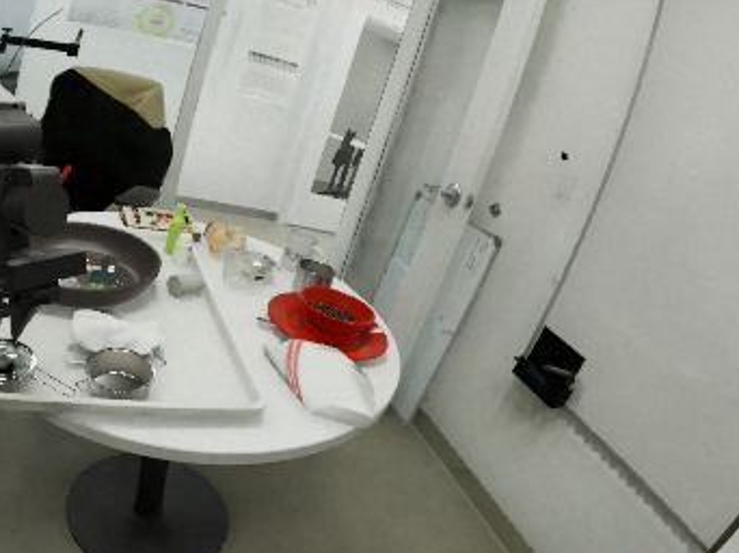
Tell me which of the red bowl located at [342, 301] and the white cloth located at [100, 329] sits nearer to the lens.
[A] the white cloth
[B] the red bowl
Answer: A
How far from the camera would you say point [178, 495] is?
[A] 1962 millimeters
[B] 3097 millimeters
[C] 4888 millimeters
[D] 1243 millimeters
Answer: D
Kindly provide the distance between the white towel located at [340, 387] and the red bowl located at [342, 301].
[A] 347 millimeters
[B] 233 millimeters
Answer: A
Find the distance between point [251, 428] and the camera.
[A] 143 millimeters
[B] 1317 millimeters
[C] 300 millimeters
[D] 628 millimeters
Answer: D
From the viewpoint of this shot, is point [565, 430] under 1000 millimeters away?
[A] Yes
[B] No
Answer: B
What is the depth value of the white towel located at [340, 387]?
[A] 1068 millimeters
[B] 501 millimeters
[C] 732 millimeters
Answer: C
